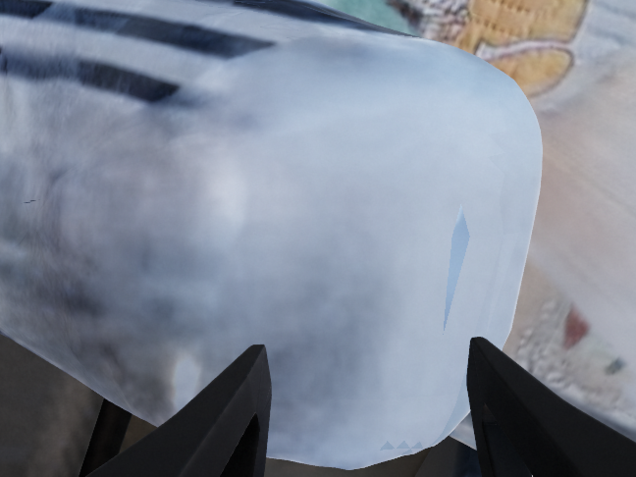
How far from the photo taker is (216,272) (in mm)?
149

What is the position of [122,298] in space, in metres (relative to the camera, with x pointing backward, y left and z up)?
(-0.161, 0.058, -0.018)

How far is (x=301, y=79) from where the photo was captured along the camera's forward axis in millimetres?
139

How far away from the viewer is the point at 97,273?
0.529ft

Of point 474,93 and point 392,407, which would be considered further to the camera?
point 392,407

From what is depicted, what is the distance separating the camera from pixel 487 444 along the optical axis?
0.317 feet

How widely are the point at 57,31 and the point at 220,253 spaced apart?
0.285 ft

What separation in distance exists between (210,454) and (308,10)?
0.130 metres

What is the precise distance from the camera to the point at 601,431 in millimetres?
65

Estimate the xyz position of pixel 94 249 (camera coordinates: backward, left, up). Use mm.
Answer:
(-160, 65, -3)

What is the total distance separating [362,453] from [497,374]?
95 millimetres

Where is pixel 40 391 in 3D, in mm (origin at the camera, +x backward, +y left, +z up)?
(-692, 346, -193)

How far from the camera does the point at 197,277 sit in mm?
151

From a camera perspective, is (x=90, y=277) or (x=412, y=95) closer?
(x=412, y=95)

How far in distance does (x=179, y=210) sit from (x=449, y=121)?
0.258 feet

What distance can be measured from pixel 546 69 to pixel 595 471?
0.766ft

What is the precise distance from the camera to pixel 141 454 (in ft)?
0.231

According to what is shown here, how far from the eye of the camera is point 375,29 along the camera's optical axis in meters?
0.158

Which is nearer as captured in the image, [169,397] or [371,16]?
[169,397]

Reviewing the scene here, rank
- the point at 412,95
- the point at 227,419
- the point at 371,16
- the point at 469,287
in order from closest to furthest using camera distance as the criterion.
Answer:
the point at 227,419, the point at 412,95, the point at 469,287, the point at 371,16

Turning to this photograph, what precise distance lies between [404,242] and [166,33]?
91 mm

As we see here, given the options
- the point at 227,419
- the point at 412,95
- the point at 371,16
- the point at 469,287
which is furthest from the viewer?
the point at 371,16

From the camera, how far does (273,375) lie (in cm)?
15.4
